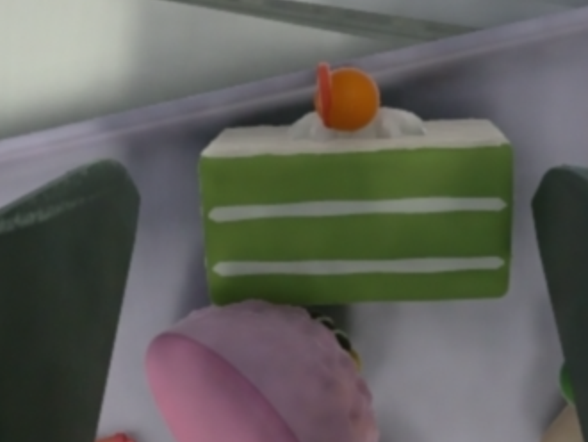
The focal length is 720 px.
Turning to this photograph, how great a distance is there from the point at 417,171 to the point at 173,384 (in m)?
0.071

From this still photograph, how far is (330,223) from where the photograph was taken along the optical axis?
0.149 m

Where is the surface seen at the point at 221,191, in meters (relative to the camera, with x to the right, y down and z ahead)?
(-0.015, -0.006, 0.149)

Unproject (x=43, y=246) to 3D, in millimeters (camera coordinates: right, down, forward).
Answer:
(-37, 4, 109)

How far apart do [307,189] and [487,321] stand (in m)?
0.066

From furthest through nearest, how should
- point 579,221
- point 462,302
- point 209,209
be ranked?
point 462,302, point 209,209, point 579,221

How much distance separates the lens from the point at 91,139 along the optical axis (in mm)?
173

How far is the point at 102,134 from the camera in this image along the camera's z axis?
168mm

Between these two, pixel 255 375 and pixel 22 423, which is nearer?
pixel 22 423

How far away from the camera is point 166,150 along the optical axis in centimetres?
17.9

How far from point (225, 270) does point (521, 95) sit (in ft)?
0.270

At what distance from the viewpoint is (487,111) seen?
0.565 ft

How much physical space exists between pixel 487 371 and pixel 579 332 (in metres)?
0.061

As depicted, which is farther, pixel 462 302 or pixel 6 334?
pixel 462 302

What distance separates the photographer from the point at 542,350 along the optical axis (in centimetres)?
18.2

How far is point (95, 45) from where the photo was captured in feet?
0.586

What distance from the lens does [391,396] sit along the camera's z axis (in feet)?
0.613
